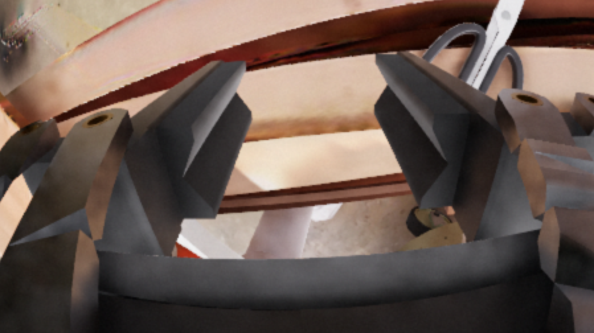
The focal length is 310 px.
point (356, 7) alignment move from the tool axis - Right by 4 centimetres, up by 2 centimetres.
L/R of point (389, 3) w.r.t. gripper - Right.
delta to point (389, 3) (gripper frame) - Right by 6 centimetres, up by 3 centimetres, forward by 13 centimetres.
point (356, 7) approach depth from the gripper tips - 14 centimetres.
